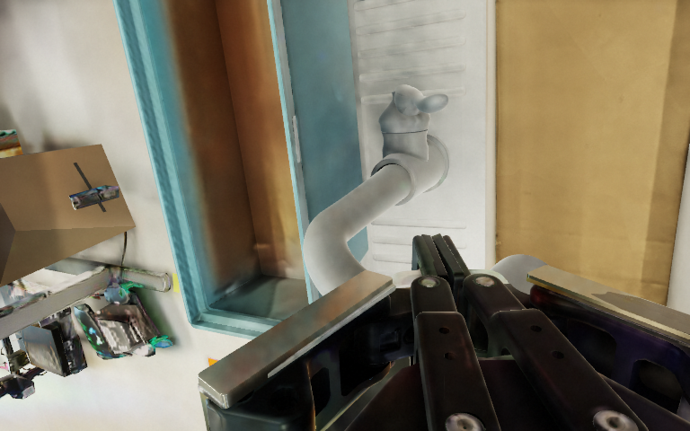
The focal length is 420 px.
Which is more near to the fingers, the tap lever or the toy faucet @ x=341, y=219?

toy faucet

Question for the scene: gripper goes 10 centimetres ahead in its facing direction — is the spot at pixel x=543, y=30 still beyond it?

Yes.

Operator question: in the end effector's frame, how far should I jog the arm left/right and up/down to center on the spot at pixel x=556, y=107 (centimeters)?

15.5 to the right and 3.6 up

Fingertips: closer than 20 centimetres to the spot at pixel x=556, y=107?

No.

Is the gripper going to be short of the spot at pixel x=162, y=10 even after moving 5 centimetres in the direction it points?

Yes.

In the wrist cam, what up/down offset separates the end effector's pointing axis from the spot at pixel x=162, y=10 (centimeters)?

10.3 up

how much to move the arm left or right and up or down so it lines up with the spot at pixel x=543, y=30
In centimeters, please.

13.8 to the right and 10.0 up

